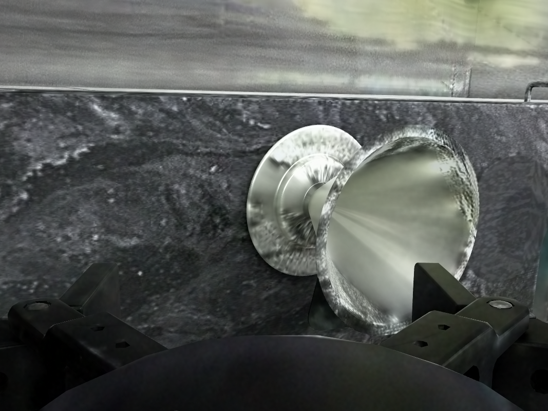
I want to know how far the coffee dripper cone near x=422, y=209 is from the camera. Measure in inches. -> 13.3in.
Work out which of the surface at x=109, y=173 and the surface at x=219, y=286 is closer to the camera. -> The surface at x=109, y=173.
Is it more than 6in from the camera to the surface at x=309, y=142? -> Yes.
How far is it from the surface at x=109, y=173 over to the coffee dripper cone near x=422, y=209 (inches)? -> 6.9in.
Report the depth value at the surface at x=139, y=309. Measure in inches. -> 12.8in.
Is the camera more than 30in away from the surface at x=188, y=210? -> No.
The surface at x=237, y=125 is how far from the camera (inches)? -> 13.2in.
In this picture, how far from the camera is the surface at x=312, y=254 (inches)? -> 14.7in.
